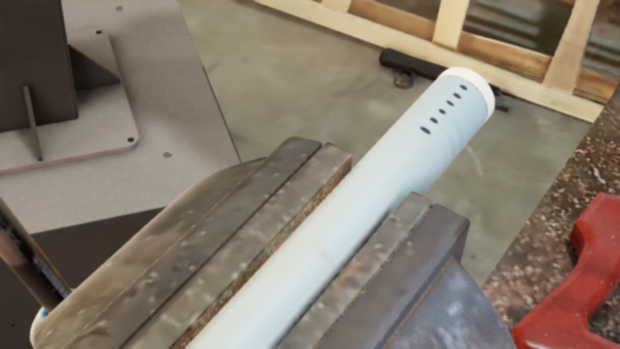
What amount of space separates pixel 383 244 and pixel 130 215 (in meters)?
0.92

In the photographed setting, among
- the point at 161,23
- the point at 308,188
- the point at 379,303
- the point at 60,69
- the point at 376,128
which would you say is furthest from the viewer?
the point at 376,128

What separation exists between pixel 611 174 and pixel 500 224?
1031 millimetres

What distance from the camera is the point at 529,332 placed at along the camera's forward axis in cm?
51.7

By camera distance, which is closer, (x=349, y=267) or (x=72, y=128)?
(x=349, y=267)

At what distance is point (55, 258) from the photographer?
124.2 cm

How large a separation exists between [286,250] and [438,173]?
7.7cm

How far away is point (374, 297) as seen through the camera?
12.81 inches

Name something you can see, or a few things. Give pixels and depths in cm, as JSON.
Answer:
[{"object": "white pipe", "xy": [473, 81], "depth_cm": 40.2}, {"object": "metal ring", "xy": [404, 83], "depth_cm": 185.1}, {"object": "dark bar", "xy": [423, 68], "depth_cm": 187.4}]

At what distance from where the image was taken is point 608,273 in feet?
1.80

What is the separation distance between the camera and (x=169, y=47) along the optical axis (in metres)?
1.46

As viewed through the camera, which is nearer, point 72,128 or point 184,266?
point 184,266

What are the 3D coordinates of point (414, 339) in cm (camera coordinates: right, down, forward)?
(3.4, 5.4, 32.5)

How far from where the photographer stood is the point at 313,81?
73.39 inches

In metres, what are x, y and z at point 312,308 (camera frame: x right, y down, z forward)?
(0.001, 0.043, 0.321)

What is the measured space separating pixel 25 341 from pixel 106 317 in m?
1.08

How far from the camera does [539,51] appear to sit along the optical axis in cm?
196.5

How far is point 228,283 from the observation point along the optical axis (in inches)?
12.82
